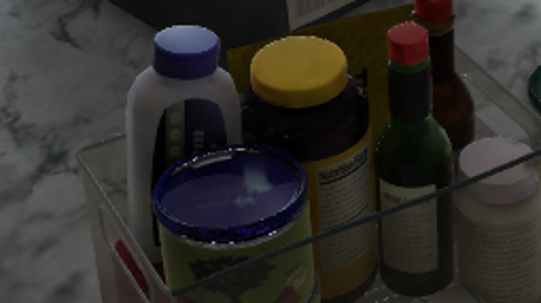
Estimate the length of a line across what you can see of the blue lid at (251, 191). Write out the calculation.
Actual size ≈ 8.7 cm
Edge pixels: (152, 191), (307, 191)
Size in pixels = 307 − 152 = 155 px
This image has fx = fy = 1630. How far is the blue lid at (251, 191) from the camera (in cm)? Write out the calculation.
Depth = focal length × actual size ÷ size in pixels = 1630 × 8.7 ÷ 155 = 91.5 cm
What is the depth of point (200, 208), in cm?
88.5
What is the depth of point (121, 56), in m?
1.27
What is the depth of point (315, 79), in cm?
93.5
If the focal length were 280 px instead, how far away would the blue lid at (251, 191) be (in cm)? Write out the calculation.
Depth = focal length × actual size ÷ size in pixels = 280 × 8.7 ÷ 155 = 15.7 cm
